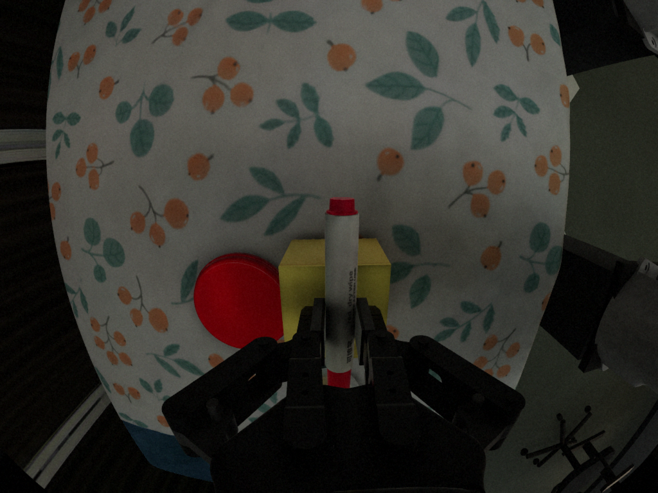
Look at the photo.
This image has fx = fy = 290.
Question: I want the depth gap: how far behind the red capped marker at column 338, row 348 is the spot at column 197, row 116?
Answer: Roughly 5.6 centimeters.

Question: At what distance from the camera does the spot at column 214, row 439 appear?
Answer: Roughly 7.6 centimeters.

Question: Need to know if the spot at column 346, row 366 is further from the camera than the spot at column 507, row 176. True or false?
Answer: False.

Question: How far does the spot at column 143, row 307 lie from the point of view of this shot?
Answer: Roughly 26.5 centimeters.

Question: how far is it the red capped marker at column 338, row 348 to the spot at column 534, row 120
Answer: Roughly 26.7 centimeters.

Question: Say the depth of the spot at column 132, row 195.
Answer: Roughly 23.3 centimeters.

